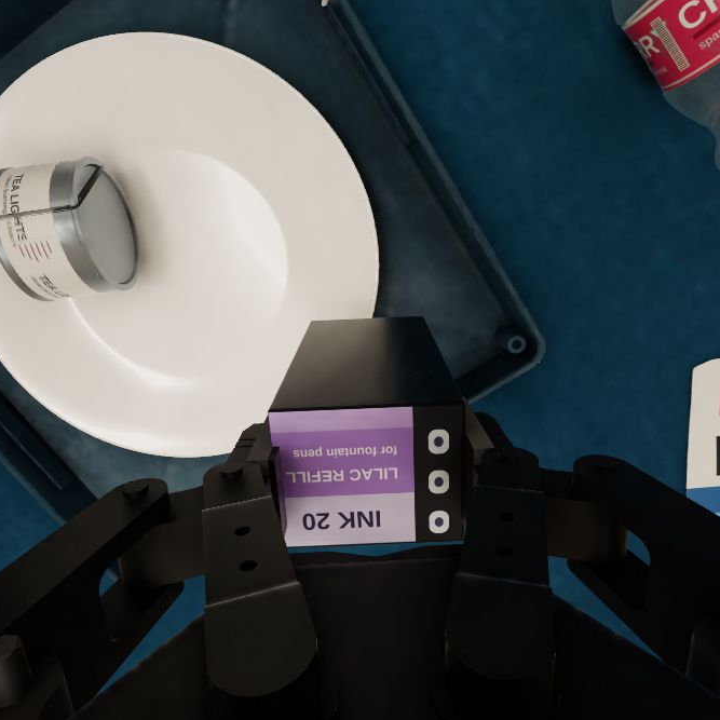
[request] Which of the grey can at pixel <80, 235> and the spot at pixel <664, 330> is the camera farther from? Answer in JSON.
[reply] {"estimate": "spot at pixel <664, 330>"}
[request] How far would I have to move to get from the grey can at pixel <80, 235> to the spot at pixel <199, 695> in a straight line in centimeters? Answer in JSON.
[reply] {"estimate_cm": 20.1}
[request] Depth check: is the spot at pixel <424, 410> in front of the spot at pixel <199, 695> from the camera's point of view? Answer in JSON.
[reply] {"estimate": false}
